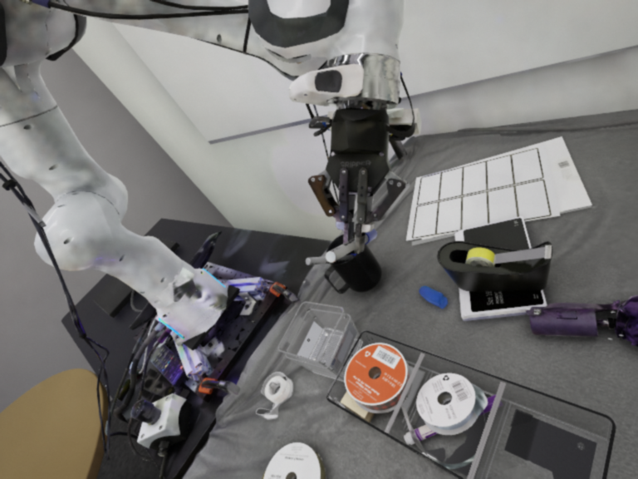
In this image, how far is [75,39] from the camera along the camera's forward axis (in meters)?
0.544

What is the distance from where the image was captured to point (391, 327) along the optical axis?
64.1 centimetres

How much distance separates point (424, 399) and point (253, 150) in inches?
53.92

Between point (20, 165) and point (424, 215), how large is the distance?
74.4 cm

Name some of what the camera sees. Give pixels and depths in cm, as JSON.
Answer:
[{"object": "marker", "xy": [332, 255], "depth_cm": 40.2}, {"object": "ribbon spool", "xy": [460, 397], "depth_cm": 47.0}, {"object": "empty clear container", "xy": [313, 337], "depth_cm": 66.5}, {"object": "black tape dispenser", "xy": [529, 266], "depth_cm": 51.3}]

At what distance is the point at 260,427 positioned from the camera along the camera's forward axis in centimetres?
63.8

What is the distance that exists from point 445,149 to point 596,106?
0.311 meters

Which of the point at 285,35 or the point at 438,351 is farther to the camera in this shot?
the point at 438,351

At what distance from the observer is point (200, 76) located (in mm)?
1419

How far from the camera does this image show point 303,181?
1595 mm

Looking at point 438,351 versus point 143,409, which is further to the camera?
point 143,409

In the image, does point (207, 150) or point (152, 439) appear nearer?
point (152, 439)

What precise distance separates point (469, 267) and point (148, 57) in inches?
63.02

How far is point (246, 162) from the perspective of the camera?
176.0cm

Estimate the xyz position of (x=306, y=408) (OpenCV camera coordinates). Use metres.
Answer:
(-0.021, 0.292, 0.614)

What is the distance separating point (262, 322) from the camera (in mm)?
820

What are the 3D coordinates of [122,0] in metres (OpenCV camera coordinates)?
(-0.226, -0.275, 0.410)

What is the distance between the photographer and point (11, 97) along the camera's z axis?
0.515 metres
